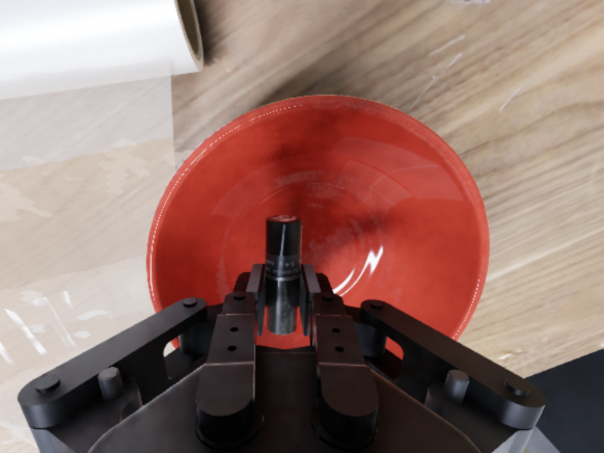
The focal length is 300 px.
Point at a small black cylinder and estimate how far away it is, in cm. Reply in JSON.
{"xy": [286, 238], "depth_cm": 13.8}
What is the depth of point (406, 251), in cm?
17.7
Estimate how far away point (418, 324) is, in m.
0.102
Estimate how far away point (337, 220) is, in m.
0.181
